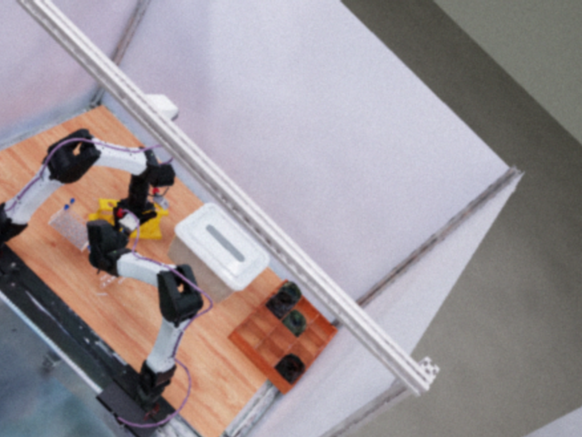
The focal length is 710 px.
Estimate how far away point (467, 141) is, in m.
2.04
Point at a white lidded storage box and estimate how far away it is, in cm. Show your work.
Position in the image: (237, 271)
Endpoints: (192, 214), (255, 277)
Span in the image = √((255 - 192)² + (277 - 214)²) = 89 px
Actual span ≈ 29.2 cm
Distance from the camera = focal length · actual span / span in the image = 710 · 29.2 / 89 = 232.9 cm
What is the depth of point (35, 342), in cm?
193.1
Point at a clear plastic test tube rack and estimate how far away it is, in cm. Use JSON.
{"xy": [81, 230], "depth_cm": 217.6}
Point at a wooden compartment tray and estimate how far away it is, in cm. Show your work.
Position in the image: (263, 342)
Endpoints: (256, 308), (312, 363)
Span in the image = √((312 - 256)² + (363 - 308)²) = 78 px
Actual span ≈ 26.8 cm
Distance from the camera = focal length · actual span / span in the image = 710 · 26.8 / 78 = 243.9 cm
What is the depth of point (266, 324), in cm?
241.6
